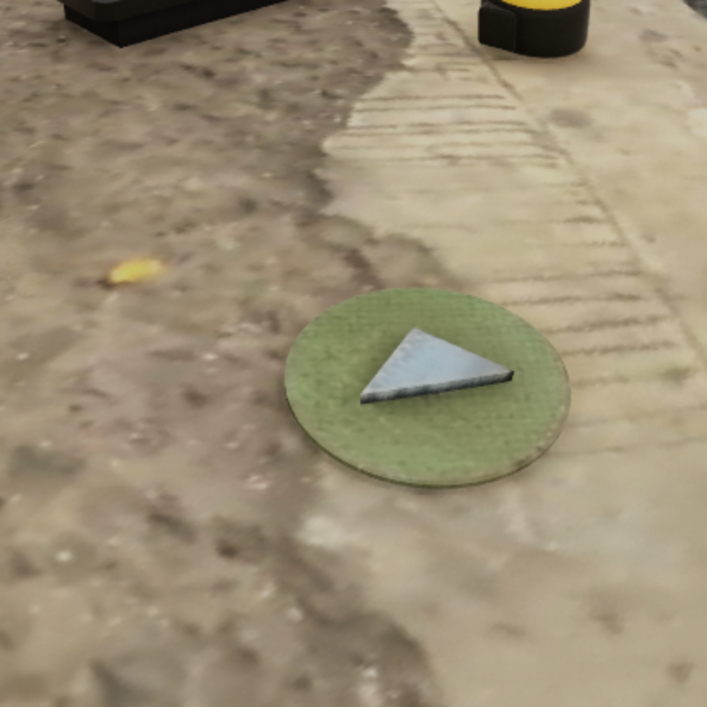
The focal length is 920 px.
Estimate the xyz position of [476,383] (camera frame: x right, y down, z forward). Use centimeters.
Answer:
(3.4, 0.9, 25.1)

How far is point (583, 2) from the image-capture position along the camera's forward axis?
42.2cm

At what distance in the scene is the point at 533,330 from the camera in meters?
0.272

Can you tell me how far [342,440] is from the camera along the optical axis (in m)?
0.234

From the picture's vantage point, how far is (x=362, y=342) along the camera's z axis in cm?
26.4

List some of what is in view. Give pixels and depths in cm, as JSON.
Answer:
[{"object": "green cutting disc", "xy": [480, 416], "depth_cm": 24.4}, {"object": "tape measure", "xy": [549, 28], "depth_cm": 41.9}]

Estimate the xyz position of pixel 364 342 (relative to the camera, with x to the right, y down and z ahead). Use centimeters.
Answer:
(0.3, -0.3, 26.4)

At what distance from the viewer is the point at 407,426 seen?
239 mm

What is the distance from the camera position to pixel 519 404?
0.813 feet

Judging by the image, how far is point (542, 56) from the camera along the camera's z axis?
43.0 centimetres

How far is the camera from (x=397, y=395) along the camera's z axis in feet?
0.805
